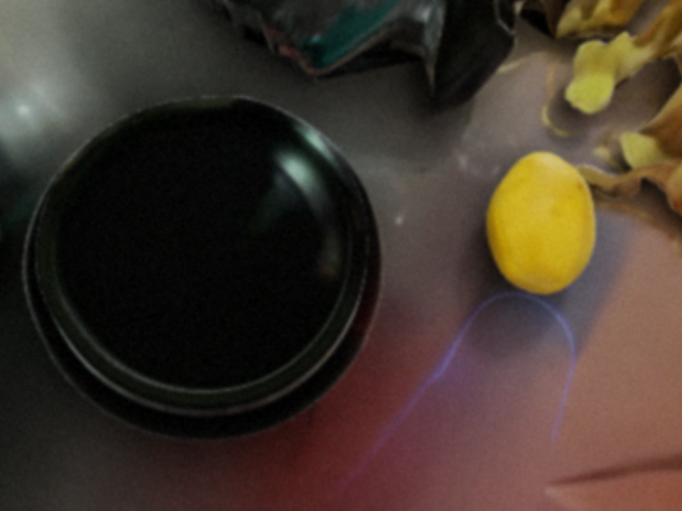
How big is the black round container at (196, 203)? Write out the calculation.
Actual span ≈ 17.0 cm
Opposite edges: (80, 393), (331, 143)
Span in the image = √((331 − 80)² + (393 − 143)²) = 354 px
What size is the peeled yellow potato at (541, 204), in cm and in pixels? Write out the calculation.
Actual span ≈ 7.8 cm
Opposite edges: (541, 152), (541, 292)
Span in the image = 292 − 152 = 140 px
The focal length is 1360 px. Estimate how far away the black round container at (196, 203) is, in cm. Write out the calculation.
Depth = focal length × actual span ÷ span in the image = 1360 × 17.0 ÷ 354 = 65.3 cm
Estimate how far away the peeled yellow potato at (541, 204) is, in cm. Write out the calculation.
Depth = focal length × actual span ÷ span in the image = 1360 × 7.8 ÷ 140 = 75.8 cm
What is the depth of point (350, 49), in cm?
72.5
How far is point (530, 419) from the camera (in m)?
0.711
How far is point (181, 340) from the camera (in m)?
0.639
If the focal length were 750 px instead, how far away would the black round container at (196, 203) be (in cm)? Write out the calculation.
Depth = focal length × actual span ÷ span in the image = 750 × 17.0 ÷ 354 = 36.0 cm
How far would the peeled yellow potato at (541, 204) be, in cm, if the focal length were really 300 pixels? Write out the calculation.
Depth = focal length × actual span ÷ span in the image = 300 × 7.8 ÷ 140 = 16.7 cm
